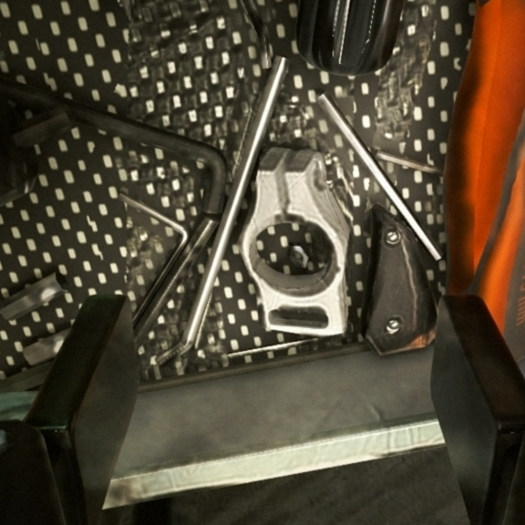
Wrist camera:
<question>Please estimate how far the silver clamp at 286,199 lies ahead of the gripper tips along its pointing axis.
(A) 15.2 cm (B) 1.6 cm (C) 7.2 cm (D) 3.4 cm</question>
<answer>C</answer>
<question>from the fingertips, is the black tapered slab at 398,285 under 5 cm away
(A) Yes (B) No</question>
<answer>B</answer>
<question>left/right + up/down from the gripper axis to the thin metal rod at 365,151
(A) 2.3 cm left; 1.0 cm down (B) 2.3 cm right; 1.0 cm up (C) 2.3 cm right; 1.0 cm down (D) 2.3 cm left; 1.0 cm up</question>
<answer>B</answer>
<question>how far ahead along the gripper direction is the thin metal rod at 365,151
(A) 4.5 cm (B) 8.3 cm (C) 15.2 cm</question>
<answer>B</answer>
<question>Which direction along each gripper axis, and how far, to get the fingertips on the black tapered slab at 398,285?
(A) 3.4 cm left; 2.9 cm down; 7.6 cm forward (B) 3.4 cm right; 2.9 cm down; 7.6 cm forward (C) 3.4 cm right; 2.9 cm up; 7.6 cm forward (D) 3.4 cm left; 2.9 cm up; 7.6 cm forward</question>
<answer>B</answer>
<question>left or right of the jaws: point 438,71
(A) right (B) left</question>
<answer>A</answer>
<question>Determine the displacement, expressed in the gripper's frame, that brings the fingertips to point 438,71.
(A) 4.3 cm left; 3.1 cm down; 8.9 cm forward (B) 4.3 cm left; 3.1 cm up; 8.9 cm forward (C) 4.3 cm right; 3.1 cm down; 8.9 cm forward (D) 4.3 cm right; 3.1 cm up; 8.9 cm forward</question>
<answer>D</answer>
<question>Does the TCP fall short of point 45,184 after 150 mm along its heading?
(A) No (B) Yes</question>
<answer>A</answer>
